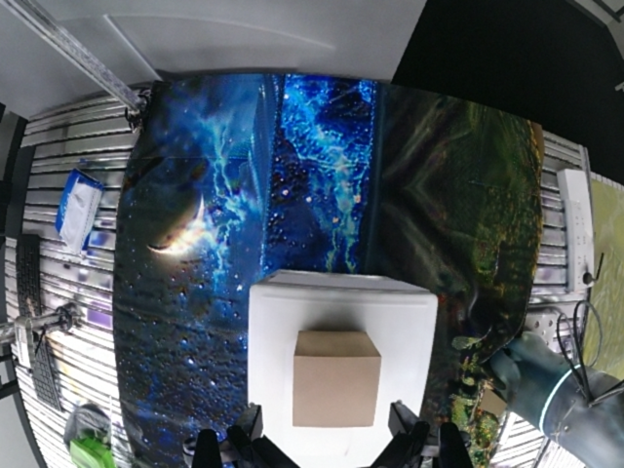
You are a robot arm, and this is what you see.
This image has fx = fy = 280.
<question>To center the gripper on pixel (364, 251), go left or right?</question>
<answer>To reach pixel (364, 251), the hand has to go right.</answer>
<question>Estimate how far pixel (288, 437) sits to the left or right of the gripper tips.</question>
<answer>Taken left-right from the claw, pixel (288, 437) is located 33 mm to the left.</answer>
<question>To point the jaws dead-on at pixel (564, 413), how much should they move horizontally and vertically in the end effector's frame?</question>
<answer>The planar move that aligns the end effector with pixel (564, 413) is 319 mm to the right and 114 mm down.</answer>
<question>Along the gripper's pointing direction, would pixel (288, 437) lie beyond a 100 mm advance?</question>
<answer>nope</answer>
<question>What distance along the pointing axis separates the jaws from pixel (364, 251)?</question>
<answer>Looking down the gripper's axis, the fingertips are behind pixel (364, 251) by 256 mm.</answer>
